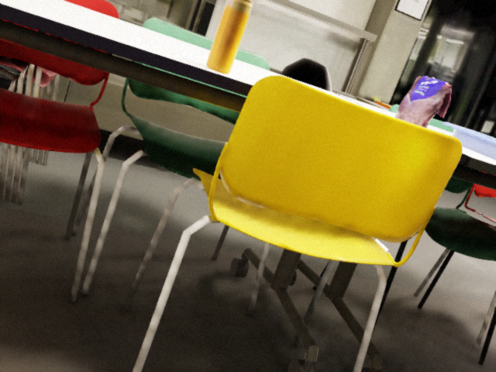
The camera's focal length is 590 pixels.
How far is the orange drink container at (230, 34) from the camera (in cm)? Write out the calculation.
Physical size ≈ 5.2 cm
Edges: (217, 30), (241, 38)
Size in the image = √((241 − 217)² + (38 − 30)²) = 25 px
Distance from the camera = focal length × physical size / size in the image = 590 × 5.2 / 25 = 122.7 cm
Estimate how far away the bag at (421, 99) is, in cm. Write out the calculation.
Physical size ≈ 11.1 cm
Edges: (406, 94), (447, 109)
Size in the image = √((447 − 406)² + (109 − 94)²) = 44 px
Distance from the camera = focal length × physical size / size in the image = 590 × 11.1 / 44 = 148.8 cm
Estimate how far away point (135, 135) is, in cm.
290.1
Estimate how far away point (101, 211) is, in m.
2.30
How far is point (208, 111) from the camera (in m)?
2.05
